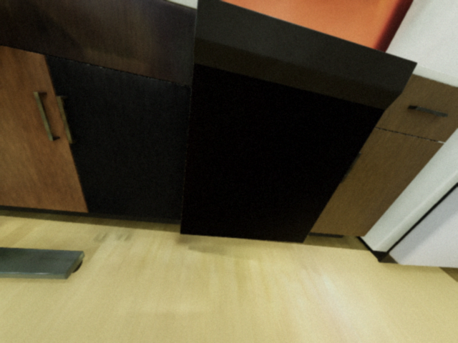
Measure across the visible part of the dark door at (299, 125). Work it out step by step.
Real size ≈ 78.5 cm
Endpoints: (291, 242), (307, 28)
Apparent size = √((307 - 291)² + (242 - 28)²) = 215 px
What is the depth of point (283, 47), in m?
0.387
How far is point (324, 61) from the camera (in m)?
0.407
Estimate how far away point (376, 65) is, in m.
0.423
